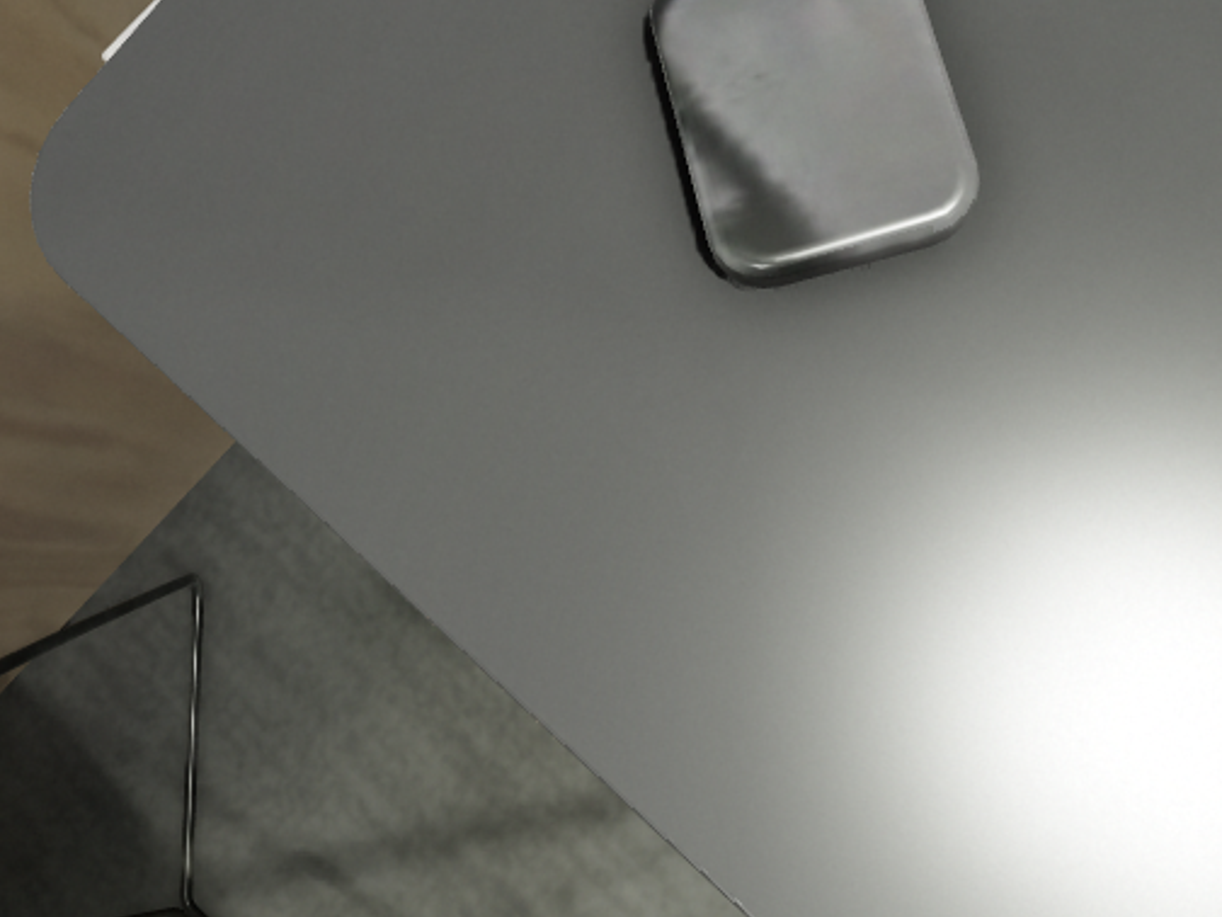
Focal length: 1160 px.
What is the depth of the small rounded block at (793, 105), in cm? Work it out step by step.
True size: about 3.1 cm
Opposite edges: (681, 136), (942, 65)
Apparent size = sqrt((942 - 681)^2 + (136 - 65)^2) = 270 px
Depth = focal length * true size / apparent size = 1160 * 3.1 / 270 = 13.3 cm
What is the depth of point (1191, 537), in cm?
12.6
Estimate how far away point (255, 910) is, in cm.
103.8
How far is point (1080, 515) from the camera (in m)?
0.128
